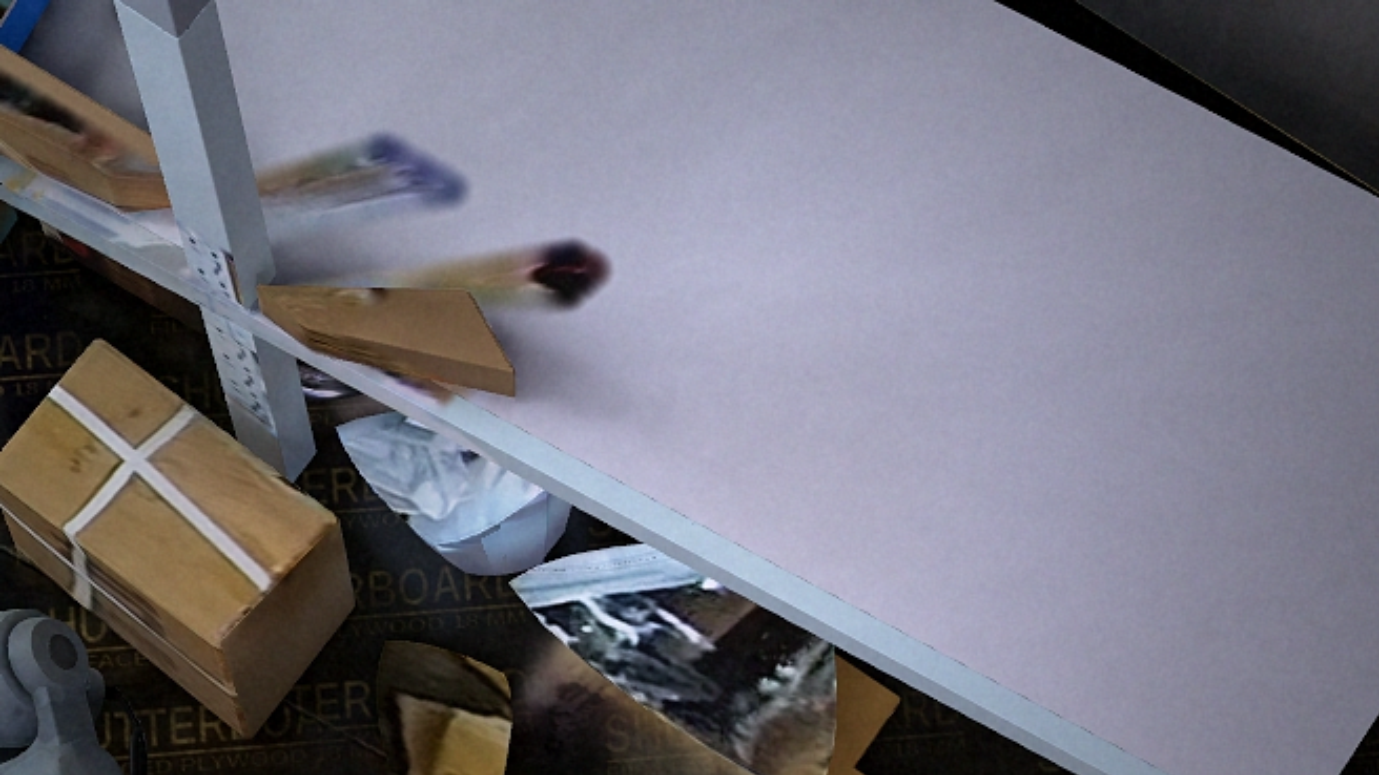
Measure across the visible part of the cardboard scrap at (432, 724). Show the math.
Physical size ≈ 11.1 cm
Endpoints: (378, 715), (510, 737)
Apparent size = √((510 - 378)² + (737 - 715)²) = 134 px
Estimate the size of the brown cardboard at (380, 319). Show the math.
Physical size ≈ 18.2 cm
Endpoints: (256, 293), (502, 346)
Apparent size = √((502 - 256)² + (346 - 293)²) = 252 px
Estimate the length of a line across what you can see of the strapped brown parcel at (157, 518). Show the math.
Physical size ≈ 31.0 cm
Endpoints: (31, 415), (319, 651)
Apparent size = √((319 - 31)² + (651 - 415)²) = 372 px
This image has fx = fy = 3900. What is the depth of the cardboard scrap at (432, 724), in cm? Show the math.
Distance from the camera = focal length · physical size / apparent size = 3900 · 11.1 / 134 = 323.1 cm
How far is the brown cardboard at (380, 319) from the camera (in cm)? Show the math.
Distance from the camera = focal length · physical size / apparent size = 3900 · 18.2 / 252 = 281.7 cm
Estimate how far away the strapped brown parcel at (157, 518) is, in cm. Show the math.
Distance from the camera = focal length · physical size / apparent size = 3900 · 31.0 / 372 = 325.0 cm
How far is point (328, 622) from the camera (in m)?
3.20
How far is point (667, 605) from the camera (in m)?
3.11
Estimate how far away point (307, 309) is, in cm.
281.1
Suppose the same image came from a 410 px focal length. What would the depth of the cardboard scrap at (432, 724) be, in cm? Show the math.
Distance from the camera = focal length · physical size / apparent size = 410 · 11.1 / 134 = 34.0 cm
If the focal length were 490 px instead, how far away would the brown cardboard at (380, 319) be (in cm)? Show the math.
Distance from the camera = focal length · physical size / apparent size = 490 · 18.2 / 252 = 35.4 cm
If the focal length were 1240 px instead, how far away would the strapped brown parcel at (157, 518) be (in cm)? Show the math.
Distance from the camera = focal length · physical size / apparent size = 1240 · 31.0 / 372 = 103.3 cm
